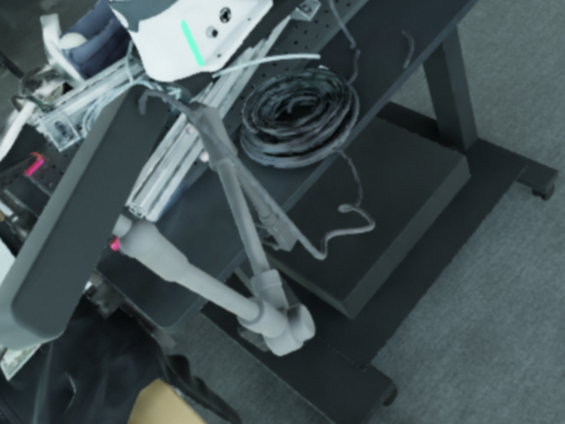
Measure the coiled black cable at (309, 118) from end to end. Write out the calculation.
Real size ≈ 15.9 cm
Endpoints: (242, 118), (357, 118)
Size in the image = 357 − 242 = 115 px
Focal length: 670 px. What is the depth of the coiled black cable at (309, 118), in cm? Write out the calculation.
Distance from the camera = focal length × real size / size in the image = 670 × 15.9 / 115 = 92.6 cm
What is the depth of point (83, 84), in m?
1.10
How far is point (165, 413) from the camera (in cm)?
91.8
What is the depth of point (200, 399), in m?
1.08
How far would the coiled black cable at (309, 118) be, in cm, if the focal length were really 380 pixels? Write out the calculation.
Distance from the camera = focal length × real size / size in the image = 380 × 15.9 / 115 = 52.5 cm
